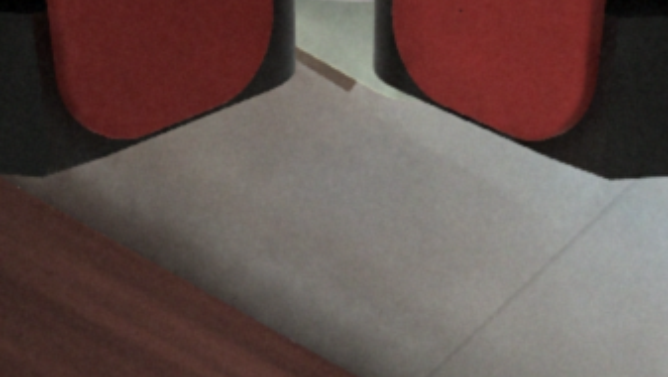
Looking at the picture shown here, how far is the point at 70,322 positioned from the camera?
107.1 cm

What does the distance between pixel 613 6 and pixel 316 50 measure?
16.5cm

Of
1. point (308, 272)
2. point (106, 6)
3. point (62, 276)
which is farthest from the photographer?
point (308, 272)

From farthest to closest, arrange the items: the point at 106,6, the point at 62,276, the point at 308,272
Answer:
the point at 308,272, the point at 62,276, the point at 106,6

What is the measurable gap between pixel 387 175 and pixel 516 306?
204 millimetres

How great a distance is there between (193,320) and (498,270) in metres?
0.311

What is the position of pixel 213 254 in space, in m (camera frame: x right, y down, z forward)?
(-0.129, 0.071, 1.230)

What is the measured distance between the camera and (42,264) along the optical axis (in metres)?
1.098

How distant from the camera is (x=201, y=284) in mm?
1261

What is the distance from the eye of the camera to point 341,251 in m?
1.187

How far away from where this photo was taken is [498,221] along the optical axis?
3.675 ft

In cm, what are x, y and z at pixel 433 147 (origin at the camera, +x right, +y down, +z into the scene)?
(9.3, -3.8, 108.3)

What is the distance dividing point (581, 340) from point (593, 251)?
4.88 inches

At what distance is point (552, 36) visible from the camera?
115 millimetres

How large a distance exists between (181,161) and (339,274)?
0.204 meters

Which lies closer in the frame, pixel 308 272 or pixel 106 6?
pixel 106 6

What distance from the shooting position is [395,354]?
1265mm

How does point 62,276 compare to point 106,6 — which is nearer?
point 106,6

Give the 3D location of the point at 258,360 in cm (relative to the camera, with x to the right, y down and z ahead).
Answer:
(-7.6, 17.3, 115.7)

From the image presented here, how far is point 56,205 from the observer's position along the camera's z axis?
1.233m

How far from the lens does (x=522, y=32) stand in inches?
4.67

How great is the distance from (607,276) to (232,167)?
0.388 metres
